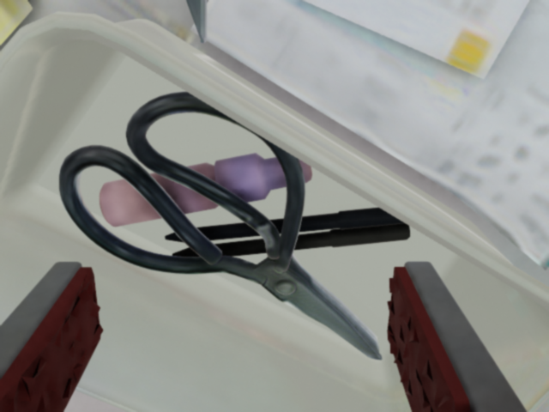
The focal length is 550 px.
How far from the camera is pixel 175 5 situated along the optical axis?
270 millimetres

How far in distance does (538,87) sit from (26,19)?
251 mm

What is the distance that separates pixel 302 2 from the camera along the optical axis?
243 millimetres

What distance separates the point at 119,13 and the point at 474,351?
0.811 ft

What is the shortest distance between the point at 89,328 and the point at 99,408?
1.146ft

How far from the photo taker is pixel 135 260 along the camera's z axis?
313 mm

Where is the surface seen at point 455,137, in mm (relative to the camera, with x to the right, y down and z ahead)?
(88, -33, 269)

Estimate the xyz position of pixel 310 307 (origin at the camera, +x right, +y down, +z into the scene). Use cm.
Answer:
(2.2, 6.2, 33.6)

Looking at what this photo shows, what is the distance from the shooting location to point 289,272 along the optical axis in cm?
31.4

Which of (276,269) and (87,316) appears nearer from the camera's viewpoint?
(87,316)

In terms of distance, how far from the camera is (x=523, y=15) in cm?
24.7

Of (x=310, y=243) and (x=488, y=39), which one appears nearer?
(x=488, y=39)

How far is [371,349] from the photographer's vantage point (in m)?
0.365

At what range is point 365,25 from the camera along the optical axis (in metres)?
0.242

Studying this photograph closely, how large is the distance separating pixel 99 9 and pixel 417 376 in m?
0.246

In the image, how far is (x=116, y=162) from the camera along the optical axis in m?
0.262

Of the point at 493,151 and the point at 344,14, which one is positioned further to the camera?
the point at 493,151
